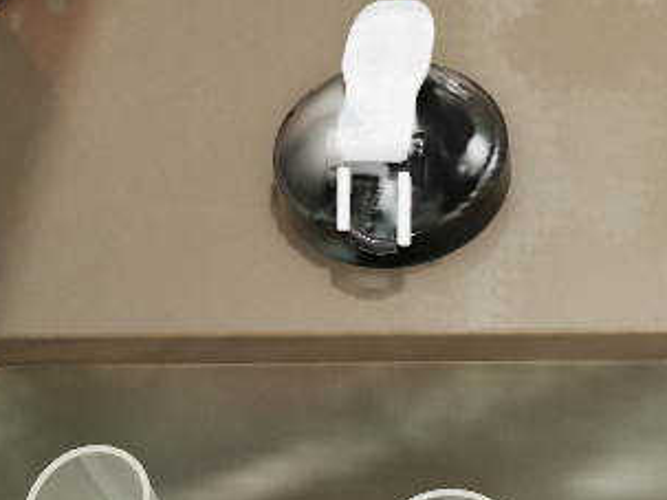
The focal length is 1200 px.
Estimate depth: pixel (390, 375). I need it in meters.
0.472
Distance of the black shaker lid @ (443, 150) from the lens (meters)?
0.452
Need depth of pixel (274, 283) from the camera. I need it in meters.
0.471
Is pixel (571, 197) farther from the camera than pixel (34, 29)? Yes or no?
No
Let me check the distance from pixel (390, 375) to the black shaker lid @ (443, 150). I need it in meters.
0.091
